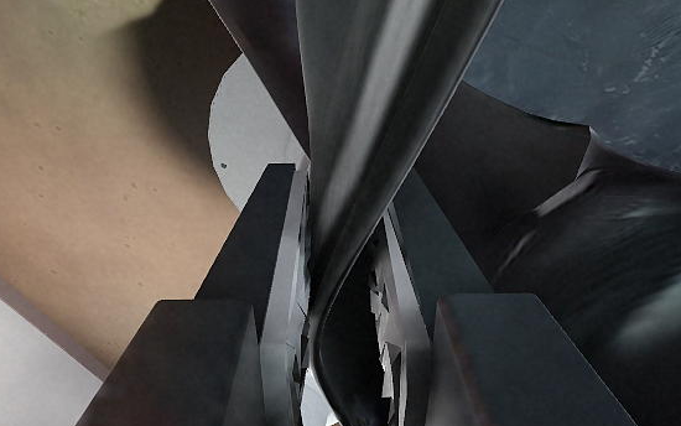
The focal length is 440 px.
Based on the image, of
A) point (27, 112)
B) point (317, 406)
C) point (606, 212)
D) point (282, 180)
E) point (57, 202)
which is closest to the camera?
point (282, 180)

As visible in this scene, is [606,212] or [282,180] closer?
[282,180]

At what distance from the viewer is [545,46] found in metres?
0.257

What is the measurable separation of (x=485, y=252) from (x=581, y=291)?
0.88 inches

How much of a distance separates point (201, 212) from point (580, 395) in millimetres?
1481

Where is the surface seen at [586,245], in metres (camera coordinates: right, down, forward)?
(0.057, 0.008, 0.105)

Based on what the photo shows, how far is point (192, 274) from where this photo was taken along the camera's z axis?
1.626m

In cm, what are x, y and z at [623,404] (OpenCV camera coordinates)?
(5.2, 3.5, 8.3)

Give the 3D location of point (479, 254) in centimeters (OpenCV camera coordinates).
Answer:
(3.2, 1.0, 10.4)

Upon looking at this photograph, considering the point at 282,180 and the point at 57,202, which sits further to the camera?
the point at 57,202

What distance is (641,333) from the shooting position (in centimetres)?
9.0

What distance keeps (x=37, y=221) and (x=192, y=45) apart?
40.45 inches

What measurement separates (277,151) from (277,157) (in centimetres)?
1.4

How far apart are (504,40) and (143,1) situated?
1.057 meters

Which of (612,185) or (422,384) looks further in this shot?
(612,185)

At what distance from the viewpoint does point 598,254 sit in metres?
0.104

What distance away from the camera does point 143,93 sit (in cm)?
119.7

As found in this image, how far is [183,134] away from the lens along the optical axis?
49.41 inches

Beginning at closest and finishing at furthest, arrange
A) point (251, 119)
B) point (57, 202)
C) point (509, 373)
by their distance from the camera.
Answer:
point (509, 373)
point (251, 119)
point (57, 202)

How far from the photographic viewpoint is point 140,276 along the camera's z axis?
1695 millimetres

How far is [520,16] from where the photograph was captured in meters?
0.249

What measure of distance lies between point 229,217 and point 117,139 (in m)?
0.412

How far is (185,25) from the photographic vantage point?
1.060 m
